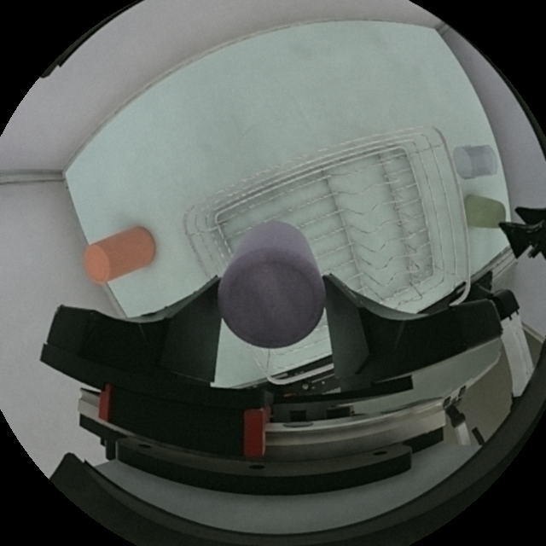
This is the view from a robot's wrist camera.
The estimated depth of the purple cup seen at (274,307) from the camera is 4.5 inches.
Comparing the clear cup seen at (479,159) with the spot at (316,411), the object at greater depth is the clear cup seen at (479,159).
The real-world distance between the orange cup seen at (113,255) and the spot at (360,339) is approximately 13.1 inches.
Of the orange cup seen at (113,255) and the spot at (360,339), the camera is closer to the spot at (360,339).
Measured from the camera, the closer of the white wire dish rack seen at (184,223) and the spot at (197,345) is the spot at (197,345).
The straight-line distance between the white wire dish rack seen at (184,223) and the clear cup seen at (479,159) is 21.4 inches.
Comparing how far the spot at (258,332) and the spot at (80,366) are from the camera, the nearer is the spot at (80,366).
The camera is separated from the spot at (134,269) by 12.6 inches.
